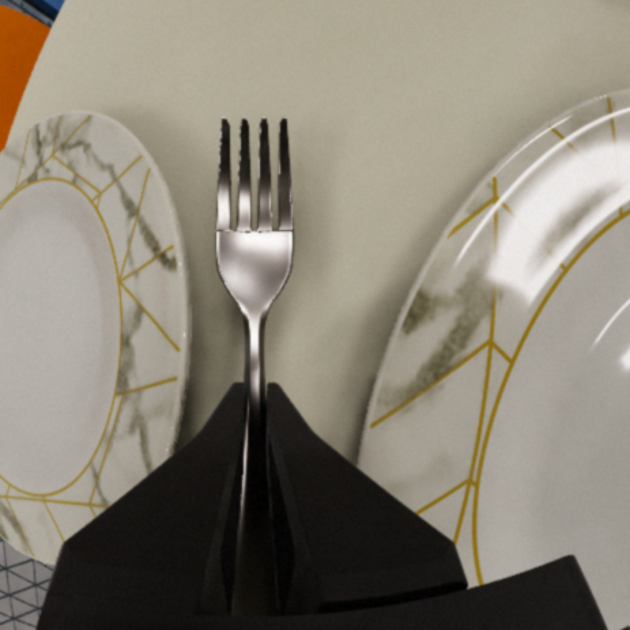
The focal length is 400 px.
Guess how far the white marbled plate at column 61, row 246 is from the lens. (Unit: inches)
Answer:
7.0 inches
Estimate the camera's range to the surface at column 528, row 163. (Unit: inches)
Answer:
4.2 inches
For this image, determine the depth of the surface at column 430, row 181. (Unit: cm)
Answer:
13.7 centimetres
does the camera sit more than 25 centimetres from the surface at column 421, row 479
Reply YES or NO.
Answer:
NO
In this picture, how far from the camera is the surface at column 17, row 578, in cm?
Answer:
82.7 centimetres
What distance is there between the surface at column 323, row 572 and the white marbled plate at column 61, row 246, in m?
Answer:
0.201 metres
